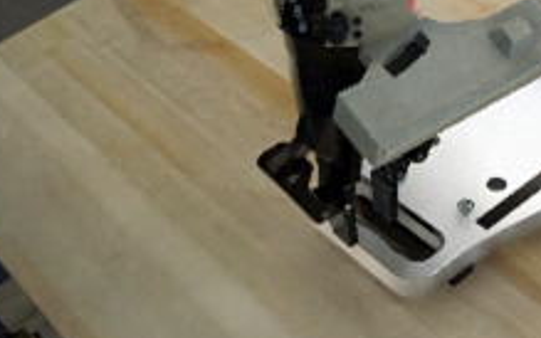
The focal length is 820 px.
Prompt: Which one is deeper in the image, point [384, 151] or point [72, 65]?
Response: point [72, 65]

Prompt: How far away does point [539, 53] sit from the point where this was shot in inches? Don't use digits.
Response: sixteen inches

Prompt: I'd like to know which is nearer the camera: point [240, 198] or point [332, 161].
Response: point [332, 161]

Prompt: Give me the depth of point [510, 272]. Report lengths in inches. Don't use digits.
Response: twenty-three inches

